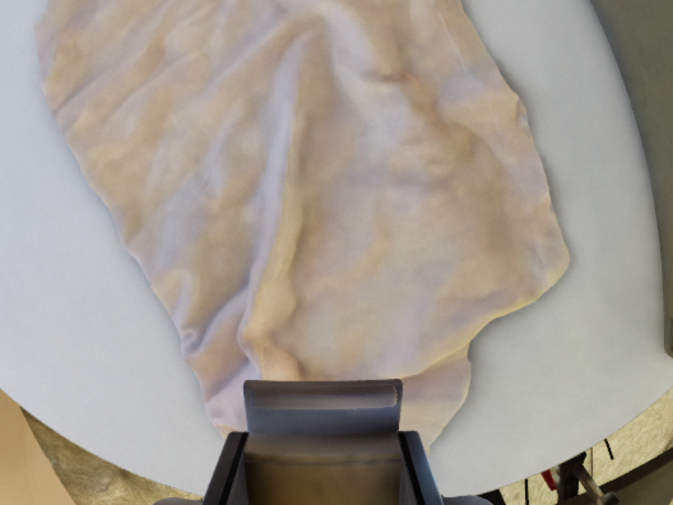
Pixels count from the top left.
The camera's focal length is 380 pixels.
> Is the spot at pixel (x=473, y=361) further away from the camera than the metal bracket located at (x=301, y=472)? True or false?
true
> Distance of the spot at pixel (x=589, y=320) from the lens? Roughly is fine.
24 cm
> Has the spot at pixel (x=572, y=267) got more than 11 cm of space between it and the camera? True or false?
true
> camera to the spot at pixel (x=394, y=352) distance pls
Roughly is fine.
23 cm
